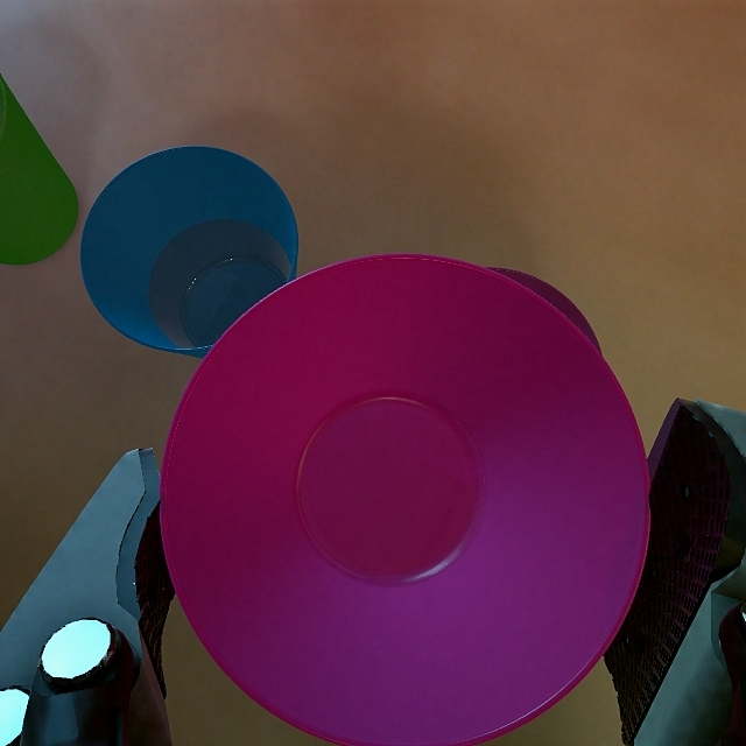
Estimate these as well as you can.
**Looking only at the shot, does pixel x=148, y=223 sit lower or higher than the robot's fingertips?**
In the shot, pixel x=148, y=223 appears higher than the robot's fingertips.

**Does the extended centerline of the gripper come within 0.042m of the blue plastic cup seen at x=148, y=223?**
no

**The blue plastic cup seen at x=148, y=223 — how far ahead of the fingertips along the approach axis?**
Measured along the approach axis, the fingertips are short of the blue plastic cup seen at x=148, y=223 by 0.153m.

